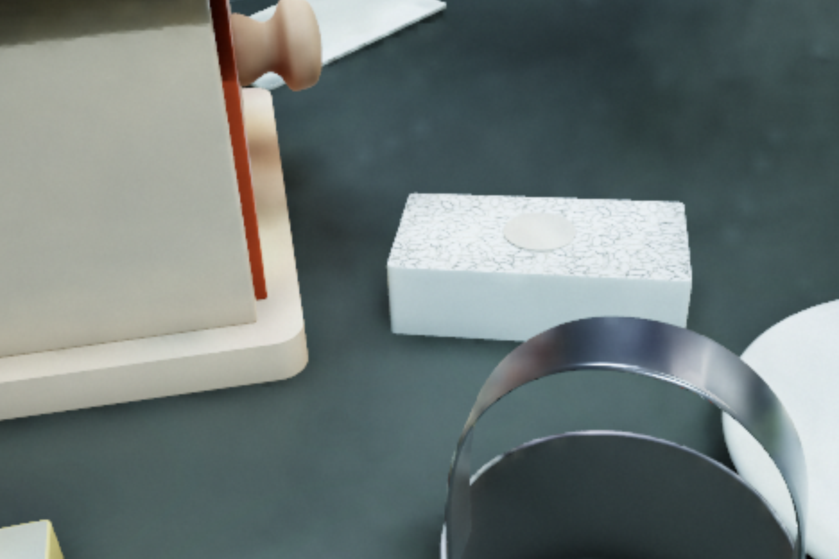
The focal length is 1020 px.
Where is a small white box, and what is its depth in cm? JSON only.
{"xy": [565, 269], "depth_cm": 24.0}
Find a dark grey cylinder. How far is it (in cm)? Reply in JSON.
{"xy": [691, 516], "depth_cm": 18.0}
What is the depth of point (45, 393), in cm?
23.8
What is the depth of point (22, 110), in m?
0.207
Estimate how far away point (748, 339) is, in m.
0.248
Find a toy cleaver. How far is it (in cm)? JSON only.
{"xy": [363, 8], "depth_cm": 43.5}
